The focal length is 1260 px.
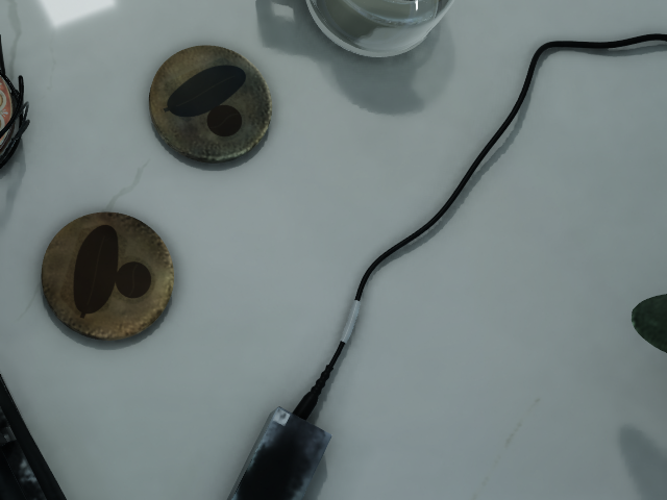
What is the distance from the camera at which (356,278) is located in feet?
3.363

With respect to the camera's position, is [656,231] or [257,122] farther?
[656,231]

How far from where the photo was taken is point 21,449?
0.900m

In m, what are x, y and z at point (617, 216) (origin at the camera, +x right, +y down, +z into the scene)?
(0.248, -0.030, 1.103)

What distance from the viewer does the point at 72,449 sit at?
931mm

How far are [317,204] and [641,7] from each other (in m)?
0.379

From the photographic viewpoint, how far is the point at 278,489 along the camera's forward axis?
92.8cm

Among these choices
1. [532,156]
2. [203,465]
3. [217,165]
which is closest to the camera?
[203,465]

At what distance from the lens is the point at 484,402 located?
1.023 metres

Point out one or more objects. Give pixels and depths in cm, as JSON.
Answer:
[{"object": "black power adapter", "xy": [275, 460], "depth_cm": 93.4}, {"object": "black cable", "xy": [356, 300], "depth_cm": 101.1}, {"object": "wire basket", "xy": [19, 107], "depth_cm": 90.8}, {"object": "round coaster", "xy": [222, 101], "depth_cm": 102.8}]

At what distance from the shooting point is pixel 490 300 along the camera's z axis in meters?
1.049

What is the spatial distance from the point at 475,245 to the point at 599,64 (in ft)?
0.723

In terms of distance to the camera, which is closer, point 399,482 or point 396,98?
point 399,482

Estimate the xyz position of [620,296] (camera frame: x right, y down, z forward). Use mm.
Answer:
(246, 40, 1081)

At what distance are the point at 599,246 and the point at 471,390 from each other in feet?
0.588

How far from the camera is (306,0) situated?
106.3cm

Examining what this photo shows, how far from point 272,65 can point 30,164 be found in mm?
219

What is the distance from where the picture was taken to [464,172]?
1077 mm
